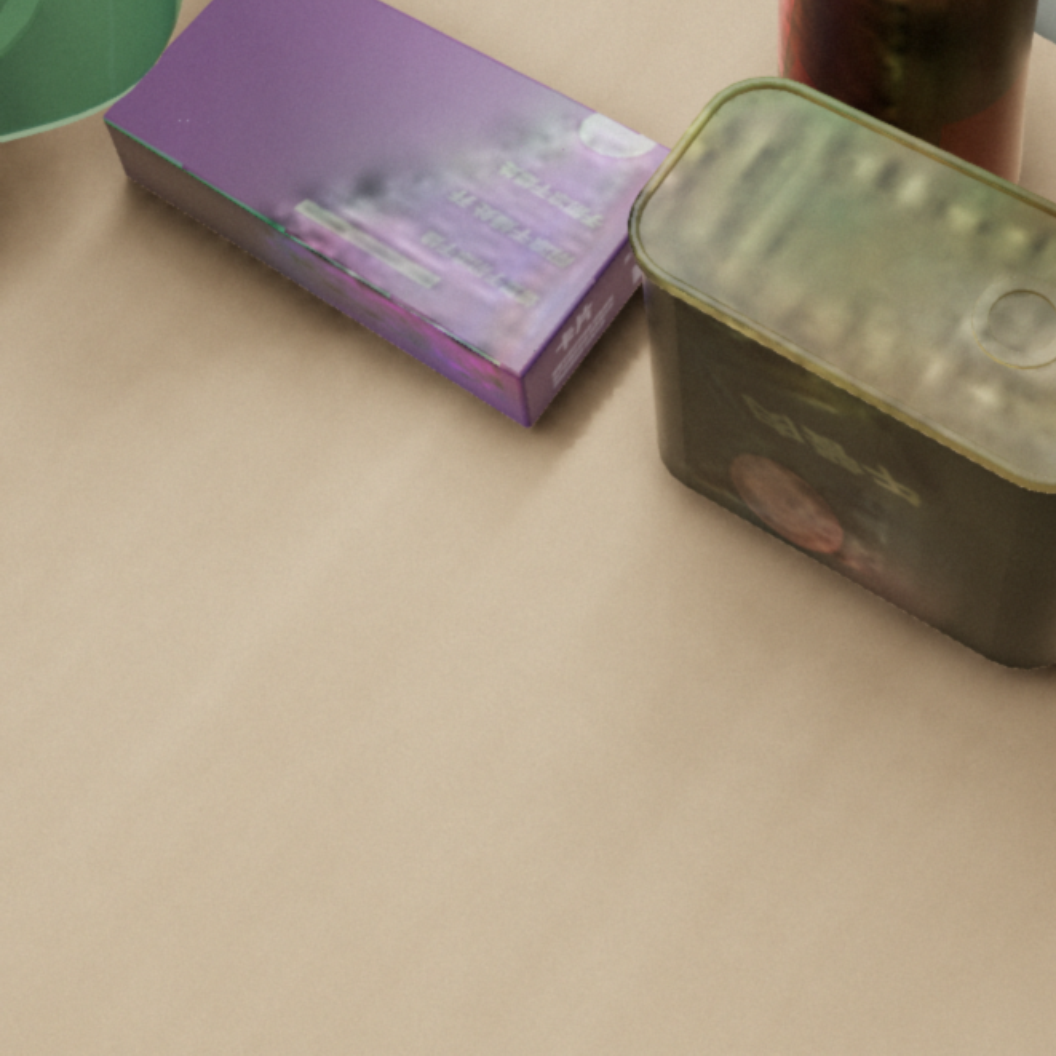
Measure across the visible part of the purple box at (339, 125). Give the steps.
Actual size ≈ 10.9 cm
Edge pixels: (185, 28), (624, 305)
Size in the image = √((624 − 185)² + (305 − 28)²) = 519 px
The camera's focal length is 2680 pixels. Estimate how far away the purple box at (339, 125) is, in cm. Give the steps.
Distance = focal length × actual size / size in the image = 2680 × 10.9 / 519 = 56.3 cm
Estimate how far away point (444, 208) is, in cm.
53.5
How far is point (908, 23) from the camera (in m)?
0.491
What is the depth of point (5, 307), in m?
0.551
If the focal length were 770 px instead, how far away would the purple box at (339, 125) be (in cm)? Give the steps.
Distance = focal length × actual size / size in the image = 770 × 10.9 / 519 = 16.2 cm
